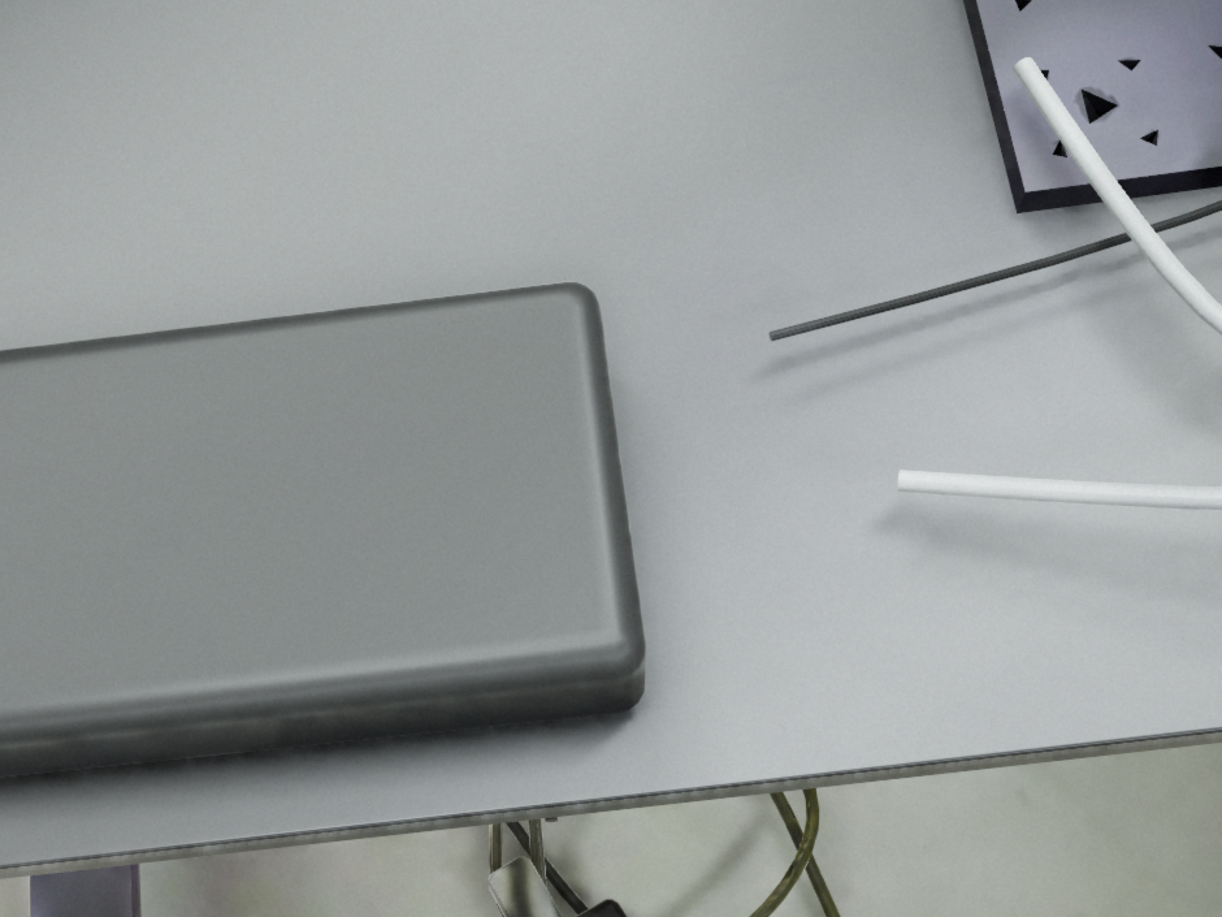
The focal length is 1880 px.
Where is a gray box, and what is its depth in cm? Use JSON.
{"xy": [271, 513], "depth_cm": 48.2}
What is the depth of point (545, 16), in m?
0.589
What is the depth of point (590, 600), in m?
0.463
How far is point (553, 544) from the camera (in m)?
0.470
